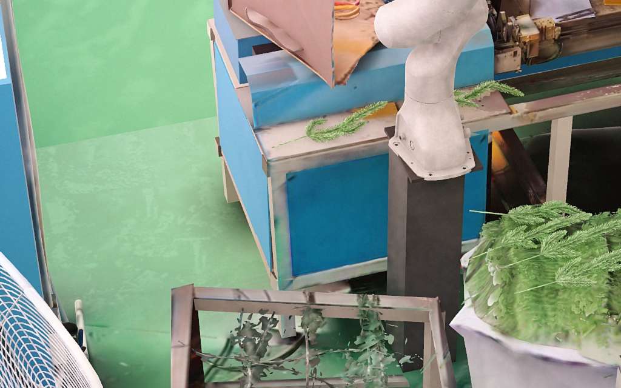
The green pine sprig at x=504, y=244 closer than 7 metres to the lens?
Yep
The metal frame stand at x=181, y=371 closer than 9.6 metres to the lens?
Yep
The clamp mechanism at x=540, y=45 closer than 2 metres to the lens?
Nope
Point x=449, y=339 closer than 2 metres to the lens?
Nope
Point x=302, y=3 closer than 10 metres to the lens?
Yep
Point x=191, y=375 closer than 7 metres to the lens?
Yep
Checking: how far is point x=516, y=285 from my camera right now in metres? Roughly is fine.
4.1 metres
